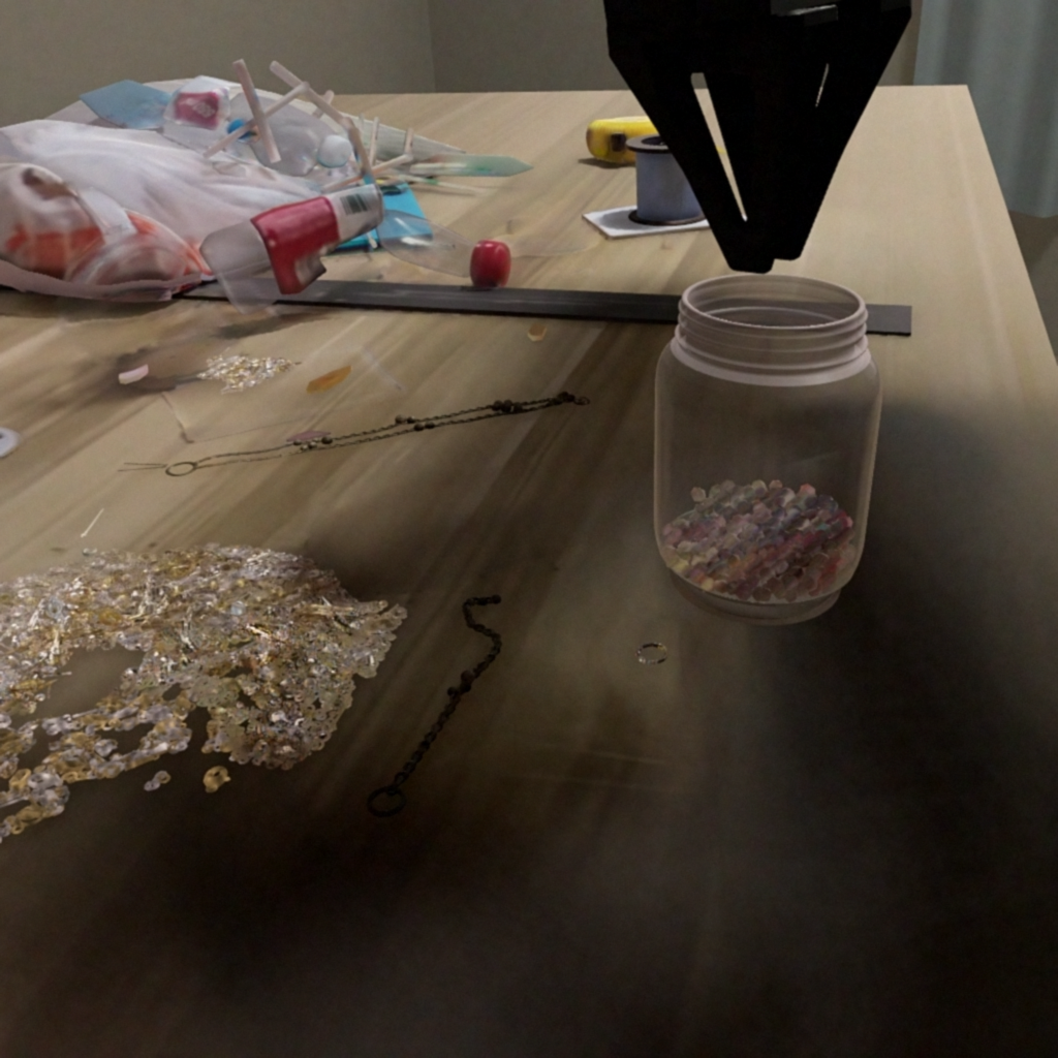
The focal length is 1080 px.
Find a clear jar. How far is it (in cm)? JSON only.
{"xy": [794, 432], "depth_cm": 35.4}
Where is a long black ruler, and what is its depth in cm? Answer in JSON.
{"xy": [358, 298], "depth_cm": 75.9}
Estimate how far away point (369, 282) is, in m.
0.79
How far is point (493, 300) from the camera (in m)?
0.74
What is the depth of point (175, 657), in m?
0.40
